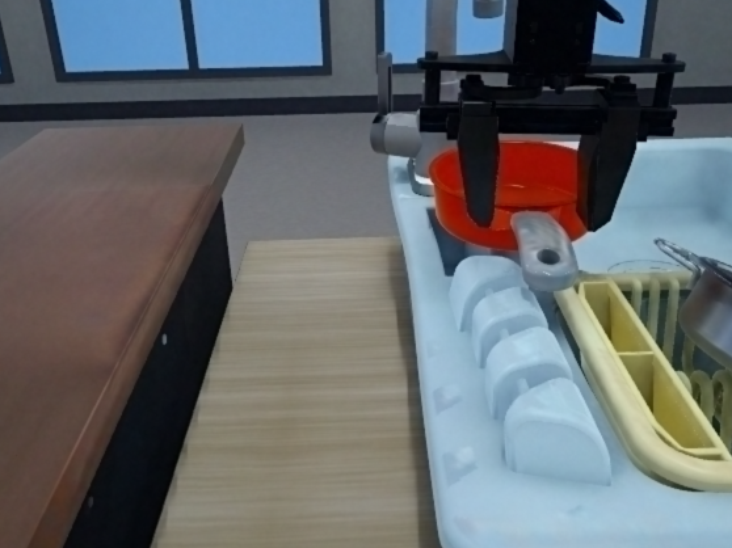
Does the camera see the point at 420,312 at a greater distance than the point at 673,220?
Answer:
no
Does the camera see the point at 659,118 at a greater distance than the point at 457,81?
Answer:
no
What distance is the point at 604,185 from the camera at?
Answer:
Depth: 0.286 m.
